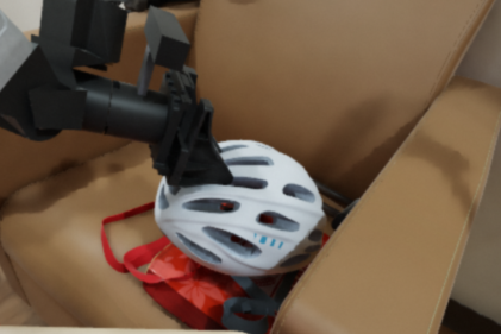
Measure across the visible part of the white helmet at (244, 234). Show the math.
Actual size ~ 18.2 cm
Opposite edges: (201, 263), (316, 187)
Size in pixels = sqrt((316 - 201)**2 + (263 - 187)**2) = 138 px
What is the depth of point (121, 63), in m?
0.732
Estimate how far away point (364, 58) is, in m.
0.666
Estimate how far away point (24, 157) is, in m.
0.655
